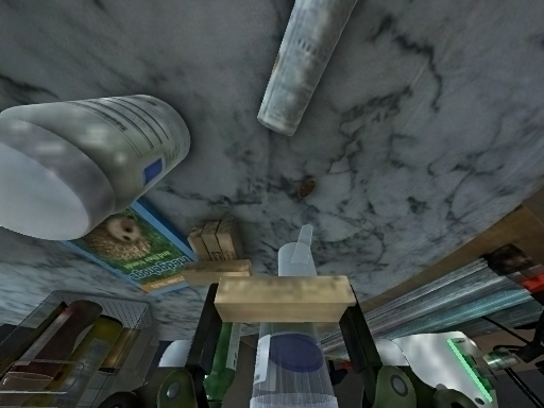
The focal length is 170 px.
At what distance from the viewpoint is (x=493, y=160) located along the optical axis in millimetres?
154

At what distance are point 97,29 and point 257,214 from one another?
0.17m

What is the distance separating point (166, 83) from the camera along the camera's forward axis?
120 millimetres

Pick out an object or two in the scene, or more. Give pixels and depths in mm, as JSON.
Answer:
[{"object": "white tube", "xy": [289, 81], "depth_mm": 95}, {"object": "wooden block", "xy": [323, 291], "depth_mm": 93}, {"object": "white pill bottle", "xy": [150, 141], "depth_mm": 93}]

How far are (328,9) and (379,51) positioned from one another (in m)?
0.06

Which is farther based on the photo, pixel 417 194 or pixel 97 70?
pixel 417 194

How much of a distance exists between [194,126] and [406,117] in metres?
0.17

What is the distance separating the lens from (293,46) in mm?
88

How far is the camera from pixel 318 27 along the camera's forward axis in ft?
0.27

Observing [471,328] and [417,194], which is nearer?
[417,194]

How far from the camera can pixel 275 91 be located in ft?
0.33

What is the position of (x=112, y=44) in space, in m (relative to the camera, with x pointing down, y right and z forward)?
(-0.102, -0.102, 0.108)

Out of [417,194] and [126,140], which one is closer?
[126,140]

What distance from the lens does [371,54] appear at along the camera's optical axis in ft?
0.36

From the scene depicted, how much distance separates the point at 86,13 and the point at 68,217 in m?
0.13

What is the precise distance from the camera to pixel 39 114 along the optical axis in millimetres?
62

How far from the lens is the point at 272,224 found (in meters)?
0.20

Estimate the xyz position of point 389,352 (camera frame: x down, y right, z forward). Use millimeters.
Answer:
(67, 53, 77)
